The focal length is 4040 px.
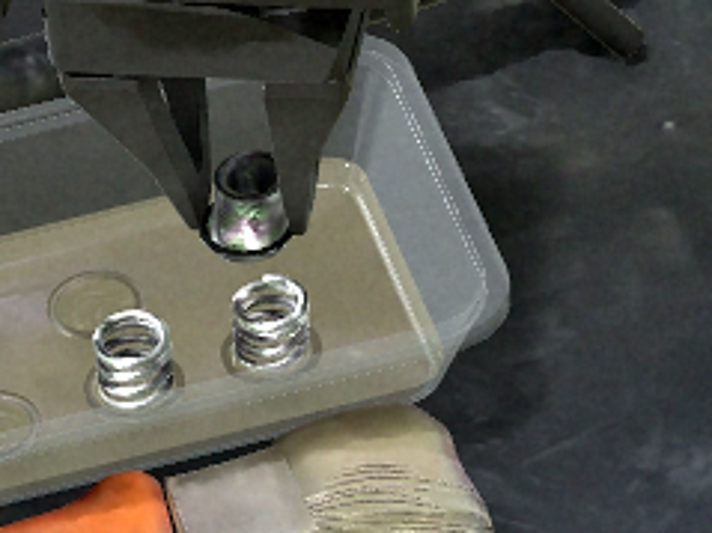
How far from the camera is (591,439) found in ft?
3.21

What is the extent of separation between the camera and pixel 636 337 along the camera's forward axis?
1.00 m

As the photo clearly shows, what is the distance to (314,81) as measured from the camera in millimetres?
940

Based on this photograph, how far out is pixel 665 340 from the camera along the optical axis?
100.2 cm

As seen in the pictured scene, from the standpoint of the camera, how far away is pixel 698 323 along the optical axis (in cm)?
100.6

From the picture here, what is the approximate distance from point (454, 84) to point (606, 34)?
0.140ft

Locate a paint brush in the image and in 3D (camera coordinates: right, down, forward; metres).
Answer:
[385,486], at (0.007, 0.052, 0.953)

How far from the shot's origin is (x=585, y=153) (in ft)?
3.47

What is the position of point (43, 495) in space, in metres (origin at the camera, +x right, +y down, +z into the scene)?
(-0.076, 0.056, 0.976)

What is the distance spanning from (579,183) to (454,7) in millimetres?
82

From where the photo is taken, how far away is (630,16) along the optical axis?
43.23 inches

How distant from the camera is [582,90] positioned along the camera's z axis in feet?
3.53

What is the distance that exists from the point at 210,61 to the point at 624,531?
14.8cm

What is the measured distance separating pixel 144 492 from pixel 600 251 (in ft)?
0.47

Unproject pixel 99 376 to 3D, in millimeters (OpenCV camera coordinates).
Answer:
(-63, 27, 987)
